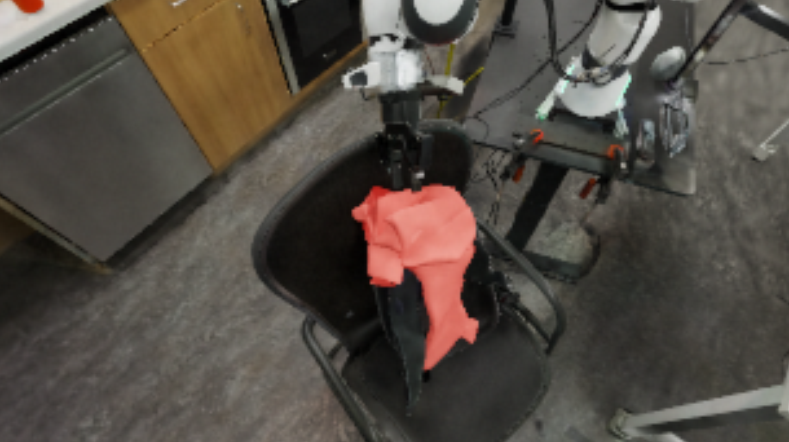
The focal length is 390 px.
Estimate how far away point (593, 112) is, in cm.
101.0
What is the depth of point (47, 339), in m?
1.578
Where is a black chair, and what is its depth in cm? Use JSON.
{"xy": [298, 262], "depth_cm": 77.5}
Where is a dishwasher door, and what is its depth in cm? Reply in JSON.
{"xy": [63, 148], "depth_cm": 126.0}
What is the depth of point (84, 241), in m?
1.487
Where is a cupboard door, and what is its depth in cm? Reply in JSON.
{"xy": [218, 91], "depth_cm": 161.6}
